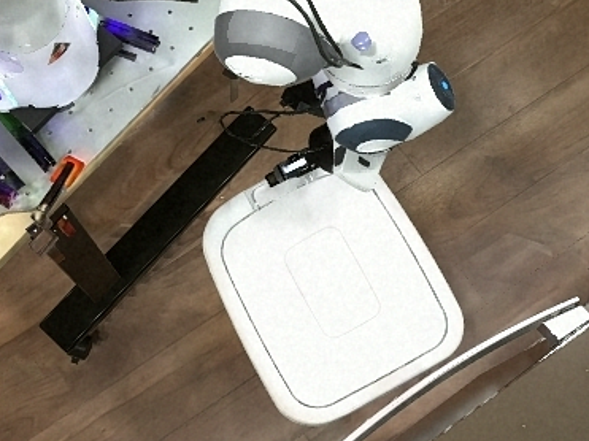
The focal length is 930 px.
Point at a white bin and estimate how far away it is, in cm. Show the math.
Pixel: (334, 292)
Endpoints: (238, 333), (420, 236)
Apparent span = √((420 - 238)² + (333 - 236)²) = 206 px
Physical span ≈ 31.9 cm
Depth = focal length × physical span / apparent span = 930 × 31.9 / 206 = 144.0 cm
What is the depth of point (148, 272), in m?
2.026
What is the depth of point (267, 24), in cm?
80.6
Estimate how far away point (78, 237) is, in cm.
156.2
